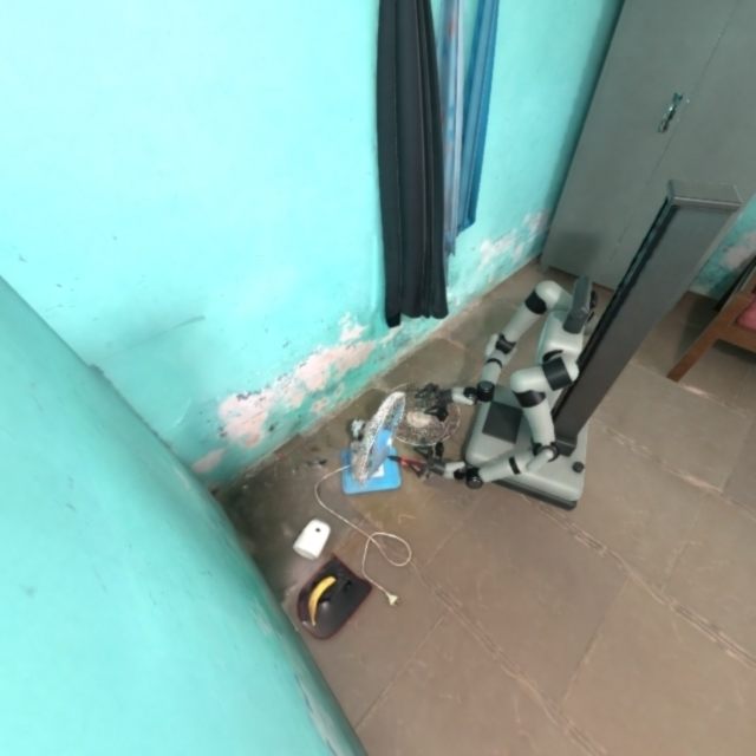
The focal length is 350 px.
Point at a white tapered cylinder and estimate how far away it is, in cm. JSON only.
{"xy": [308, 549], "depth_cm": 137.5}
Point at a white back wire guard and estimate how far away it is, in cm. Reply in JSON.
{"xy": [382, 411], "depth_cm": 142.6}
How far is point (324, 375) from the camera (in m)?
1.762
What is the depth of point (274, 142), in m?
1.022
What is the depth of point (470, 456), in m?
1.527
